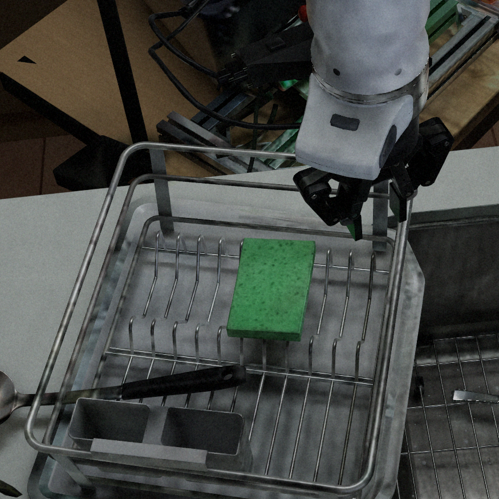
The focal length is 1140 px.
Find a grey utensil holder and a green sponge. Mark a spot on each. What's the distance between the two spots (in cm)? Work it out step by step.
Grey utensil holder: pixel (157, 438), depth ~ 99.9 cm
Green sponge: pixel (274, 295), depth ~ 116.2 cm
Difference in the image plane ~ 15.9 cm
Depth difference = 116.2 - 99.9 = 16.3 cm
Total distance = sqrt(difference in the image plane**2 + depth difference**2) = sqrt(15.9**2 + 16.3**2) = 22.8 cm
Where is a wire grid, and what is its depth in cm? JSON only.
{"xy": [424, 342], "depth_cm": 145.5}
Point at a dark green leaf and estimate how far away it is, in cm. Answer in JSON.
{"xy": [8, 488], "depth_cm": 96.1}
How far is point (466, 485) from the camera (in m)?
1.355
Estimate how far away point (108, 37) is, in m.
1.516
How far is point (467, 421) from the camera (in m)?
1.408
